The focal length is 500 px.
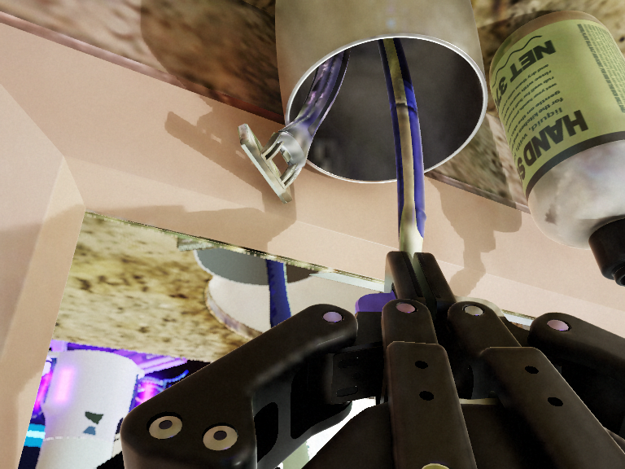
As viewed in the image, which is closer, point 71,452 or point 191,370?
point 71,452

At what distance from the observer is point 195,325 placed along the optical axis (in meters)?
0.181

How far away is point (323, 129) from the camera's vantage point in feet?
0.781

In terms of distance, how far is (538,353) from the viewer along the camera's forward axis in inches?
3.96

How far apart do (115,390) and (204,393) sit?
0.079 meters

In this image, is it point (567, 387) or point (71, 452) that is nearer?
point (567, 387)

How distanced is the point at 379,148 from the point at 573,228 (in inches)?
3.87

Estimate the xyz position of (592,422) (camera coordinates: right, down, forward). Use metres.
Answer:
(0.046, 0.031, 0.082)

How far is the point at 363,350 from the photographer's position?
0.388ft

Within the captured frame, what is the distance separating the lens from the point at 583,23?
0.870ft

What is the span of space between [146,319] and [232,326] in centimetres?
3.1

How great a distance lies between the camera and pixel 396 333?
113mm

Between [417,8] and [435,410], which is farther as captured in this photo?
[417,8]

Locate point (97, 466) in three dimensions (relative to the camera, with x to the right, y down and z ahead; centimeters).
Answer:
(-6.2, 6.7, 14.5)

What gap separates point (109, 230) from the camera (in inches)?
7.18

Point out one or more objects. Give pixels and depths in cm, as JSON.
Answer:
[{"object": "razor", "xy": [303, 126], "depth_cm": 19.4}, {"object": "toothbrush", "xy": [404, 103], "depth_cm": 19.7}]

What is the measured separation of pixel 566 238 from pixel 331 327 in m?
0.178

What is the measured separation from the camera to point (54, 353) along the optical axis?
0.154m
